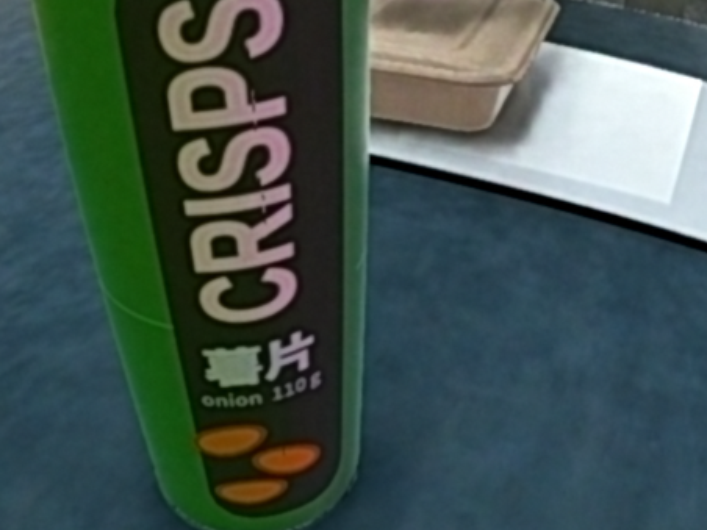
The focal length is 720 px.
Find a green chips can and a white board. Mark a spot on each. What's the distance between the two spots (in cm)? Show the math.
Green chips can: pixel (210, 180), depth ≈ 13.2 cm
White board: pixel (613, 171), depth ≈ 36.0 cm
Difference across the image ≈ 20.2 cm
Depth difference = 36.0 − 13.2 = 22.8 cm
Distance = √(difference across the image² + depth difference²) = √(20.2² + 22.8²) = 30.5 cm
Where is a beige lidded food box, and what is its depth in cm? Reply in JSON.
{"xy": [474, 114], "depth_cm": 38.0}
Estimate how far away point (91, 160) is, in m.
0.138
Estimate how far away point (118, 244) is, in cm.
15.0
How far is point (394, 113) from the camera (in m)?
0.400
